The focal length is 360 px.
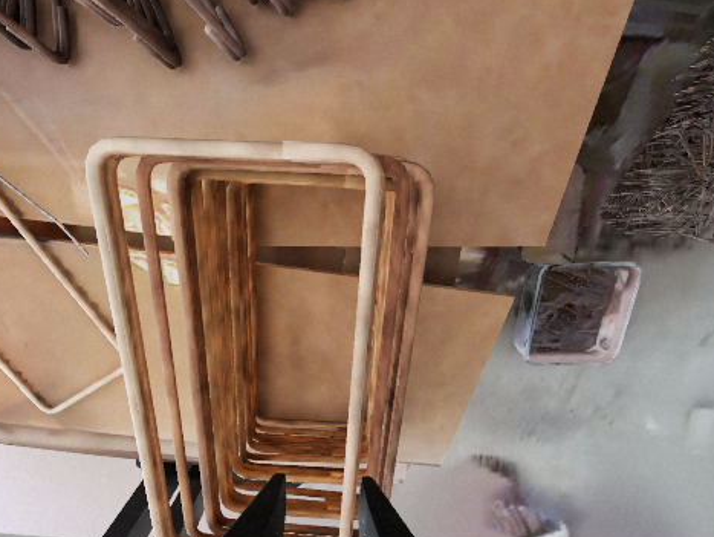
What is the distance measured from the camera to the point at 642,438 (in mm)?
1466

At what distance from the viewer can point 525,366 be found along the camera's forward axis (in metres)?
1.39

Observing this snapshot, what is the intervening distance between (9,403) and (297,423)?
0.818ft

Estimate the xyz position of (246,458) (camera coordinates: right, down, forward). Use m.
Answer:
(-0.080, 0.137, 0.232)

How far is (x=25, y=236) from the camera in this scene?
24.3 cm

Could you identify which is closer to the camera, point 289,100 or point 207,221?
point 207,221

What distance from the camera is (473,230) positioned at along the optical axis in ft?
0.89

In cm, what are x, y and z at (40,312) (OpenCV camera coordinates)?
(-24.9, 3.6, 25.8)

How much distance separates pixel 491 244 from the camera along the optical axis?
0.901ft

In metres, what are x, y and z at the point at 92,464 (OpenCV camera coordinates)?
(-1.156, 0.850, 1.330)

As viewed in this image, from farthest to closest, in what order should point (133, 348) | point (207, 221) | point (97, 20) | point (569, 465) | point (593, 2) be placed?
point (569, 465)
point (593, 2)
point (97, 20)
point (207, 221)
point (133, 348)

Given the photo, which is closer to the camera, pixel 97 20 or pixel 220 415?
pixel 220 415

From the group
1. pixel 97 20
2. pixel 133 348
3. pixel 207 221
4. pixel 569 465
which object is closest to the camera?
pixel 133 348

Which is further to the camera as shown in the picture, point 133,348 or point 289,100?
point 289,100

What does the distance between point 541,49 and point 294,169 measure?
0.20 m

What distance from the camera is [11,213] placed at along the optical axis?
24.2cm

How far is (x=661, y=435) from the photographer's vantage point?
1.47 meters

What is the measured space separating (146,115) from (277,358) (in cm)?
18.8

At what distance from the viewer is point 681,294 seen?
1.38m

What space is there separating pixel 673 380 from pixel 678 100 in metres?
0.97

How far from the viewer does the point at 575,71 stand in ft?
0.86

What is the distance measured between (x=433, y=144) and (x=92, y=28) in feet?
0.73

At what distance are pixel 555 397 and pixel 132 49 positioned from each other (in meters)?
1.61
